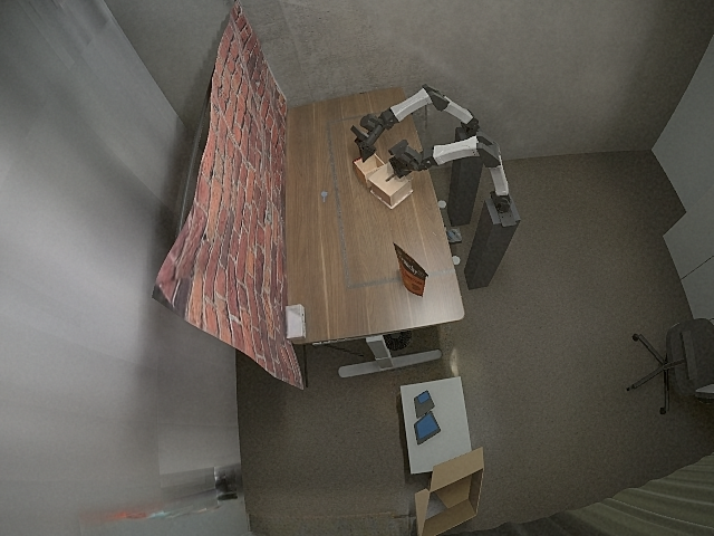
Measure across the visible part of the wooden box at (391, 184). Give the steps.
True span ≈ 18.2 cm
Endpoints: (379, 169), (403, 199)
Span in the image = √((403 − 379)² + (199 − 169)²) = 38 px
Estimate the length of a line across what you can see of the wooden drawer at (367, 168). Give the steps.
True span ≈ 13.4 cm
Endpoints: (358, 176), (380, 159)
Span in the image = √((380 − 358)² + (176 − 159)²) = 28 px
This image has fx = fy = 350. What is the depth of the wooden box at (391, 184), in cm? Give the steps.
Depth = focal length × true span ÷ span in the image = 350 × 18.2 ÷ 38 = 167.6 cm
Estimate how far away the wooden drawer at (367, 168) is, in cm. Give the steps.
Depth = focal length × true span ÷ span in the image = 350 × 13.4 ÷ 28 = 167.5 cm
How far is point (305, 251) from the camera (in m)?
1.613
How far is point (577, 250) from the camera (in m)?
2.288
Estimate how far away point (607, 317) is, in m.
2.052
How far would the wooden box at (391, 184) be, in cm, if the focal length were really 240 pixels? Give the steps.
Depth = focal length × true span ÷ span in the image = 240 × 18.2 ÷ 38 = 114.9 cm
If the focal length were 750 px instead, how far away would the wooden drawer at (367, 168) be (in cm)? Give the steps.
Depth = focal length × true span ÷ span in the image = 750 × 13.4 ÷ 28 = 358.9 cm
